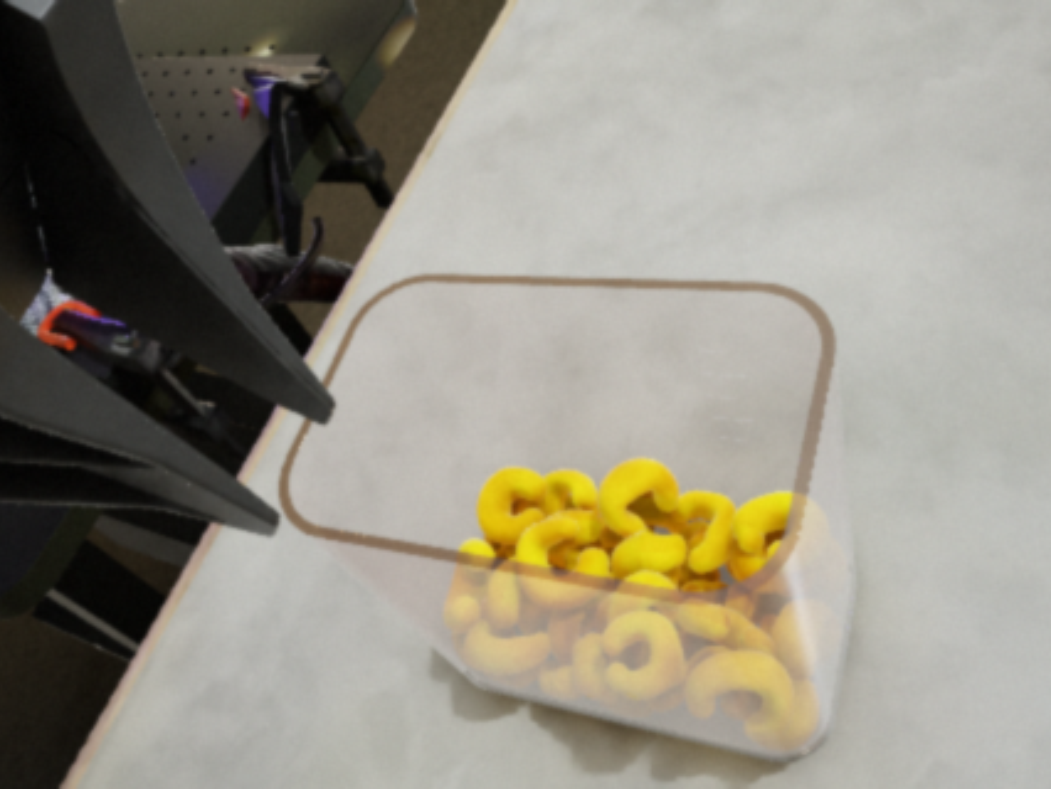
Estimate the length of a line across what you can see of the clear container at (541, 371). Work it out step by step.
True size: about 17.2 cm
Edge pixels: (281, 508), (850, 523)
Apparent size = sqrt((850 - 281)^2 + (523 - 508)^2) = 569 px
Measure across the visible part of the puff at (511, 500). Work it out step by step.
True size: about 3.3 cm
Edge pixels: (507, 544), (515, 466)
Apparent size = sqrt((515 - 507)^2 + (544 - 466)^2) = 78 px
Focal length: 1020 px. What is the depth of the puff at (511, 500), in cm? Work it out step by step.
Distance from the camera = focal length * true size / apparent size = 1020 * 3.3 / 78 = 43.2 cm
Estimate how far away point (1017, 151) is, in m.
0.47
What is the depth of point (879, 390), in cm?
43.0
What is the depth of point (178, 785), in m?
0.45
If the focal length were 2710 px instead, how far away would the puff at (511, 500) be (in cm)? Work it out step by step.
Distance from the camera = focal length * true size / apparent size = 2710 * 3.3 / 78 = 114.7 cm
